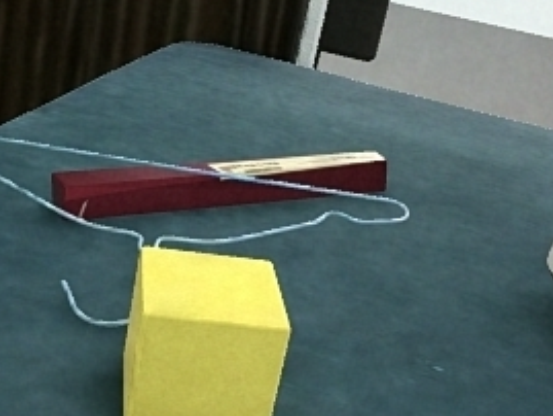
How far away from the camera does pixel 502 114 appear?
239.7 centimetres

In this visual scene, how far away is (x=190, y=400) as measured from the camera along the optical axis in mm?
437

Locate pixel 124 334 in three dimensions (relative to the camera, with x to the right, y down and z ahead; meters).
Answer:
(-0.090, 0.074, 0.524)

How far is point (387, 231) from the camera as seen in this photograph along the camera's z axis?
0.751m

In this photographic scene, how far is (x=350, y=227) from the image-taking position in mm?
744

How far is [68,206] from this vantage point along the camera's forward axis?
0.641m

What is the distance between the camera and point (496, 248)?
766mm

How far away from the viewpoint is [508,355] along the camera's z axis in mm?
596

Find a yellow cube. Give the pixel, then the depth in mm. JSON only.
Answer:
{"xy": [210, 355], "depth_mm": 428}

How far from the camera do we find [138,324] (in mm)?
422
